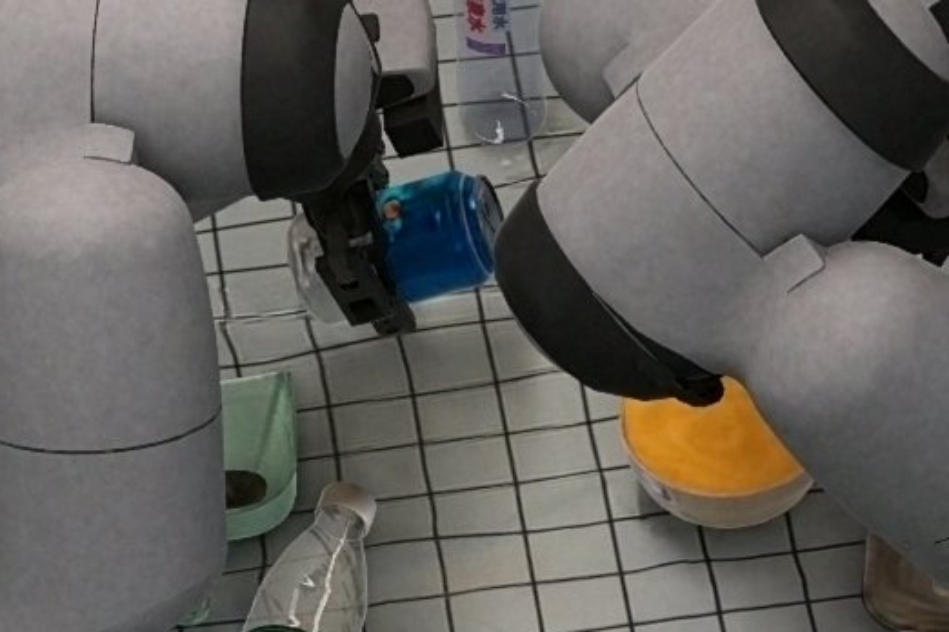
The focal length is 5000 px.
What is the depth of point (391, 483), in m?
2.795
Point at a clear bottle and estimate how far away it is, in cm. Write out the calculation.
Pixel: (288, 631)
Edge pixels: (258, 590), (361, 627)
Size in pixels = √((361 - 258)² + (627 - 590)²) = 109 px
Actual size ≈ 5.9 cm
Depth = focal length × actual size / size in pixels = 5000 × 5.9 / 109 = 270.6 cm
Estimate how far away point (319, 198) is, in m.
2.702
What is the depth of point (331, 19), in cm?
212.9
